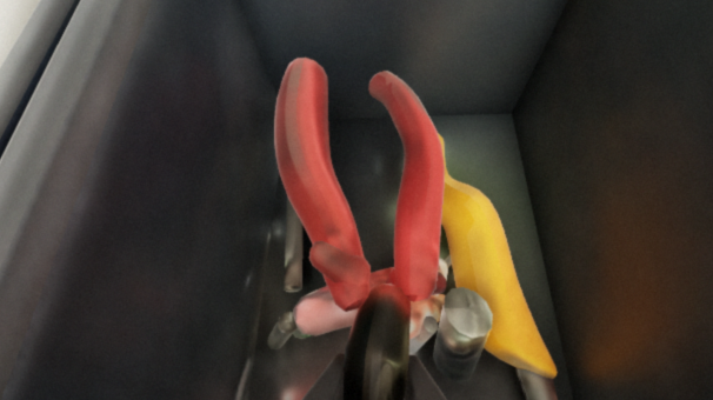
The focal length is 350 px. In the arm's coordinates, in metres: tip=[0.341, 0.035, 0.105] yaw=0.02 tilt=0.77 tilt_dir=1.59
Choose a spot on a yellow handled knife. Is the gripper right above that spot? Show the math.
Yellow handled knife: pixel (512, 321)
Spot straight below the gripper: (378, 370)
Offset right in the image ≈ 0.052 m
Offset up in the image ≈ 0.018 m
Image right, in the arm's axes = (cos(yaw), sin(yaw)) = (cos(0.02), sin(0.02)) = (1.000, 0.020)
Image up, in the arm's axes = (-sin(yaw), cos(yaw)) = (-0.020, 1.000)
Move = offset right * image right + offset up * image up = 0.052 * (1.000, 0.020) + 0.018 * (-0.020, 1.000) = (0.052, 0.019) m
New position = tip + move = (0.341, 0.035) + (0.052, 0.019) = (0.393, 0.054) m
Length of the move = sqrt(0.052^2 + 0.019^2) = 0.055 m
Lined up (within 0.02 m)? 0.055 >= 0.02, so no
